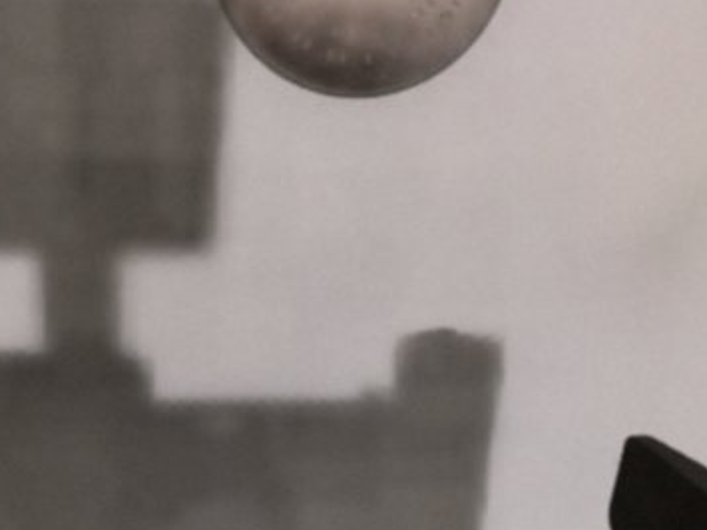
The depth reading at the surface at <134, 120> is 16 cm.
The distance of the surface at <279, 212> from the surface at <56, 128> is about 4 cm.
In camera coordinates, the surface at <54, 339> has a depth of 17 cm.
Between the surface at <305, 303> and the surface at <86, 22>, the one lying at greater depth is the surface at <305, 303>.
